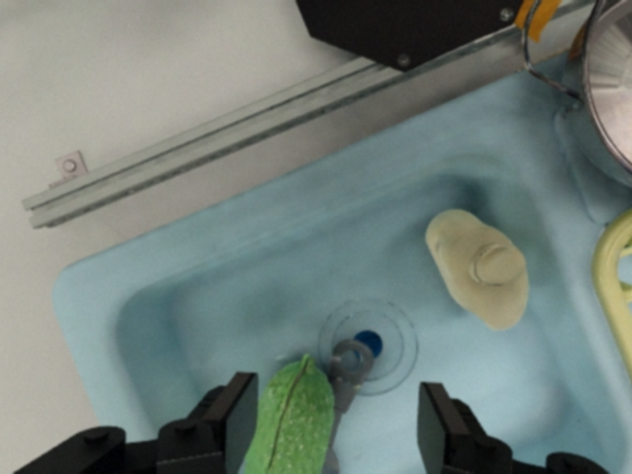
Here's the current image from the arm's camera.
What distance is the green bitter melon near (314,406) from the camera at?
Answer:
22.6 cm
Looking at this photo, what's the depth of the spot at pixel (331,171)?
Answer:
19.2 cm
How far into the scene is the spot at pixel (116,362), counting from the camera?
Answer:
21.0 cm
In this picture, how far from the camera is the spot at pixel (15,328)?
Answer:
32.3 cm
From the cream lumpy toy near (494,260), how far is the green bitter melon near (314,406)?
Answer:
12.8 cm
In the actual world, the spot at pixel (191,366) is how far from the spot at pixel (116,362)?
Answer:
5.6 cm
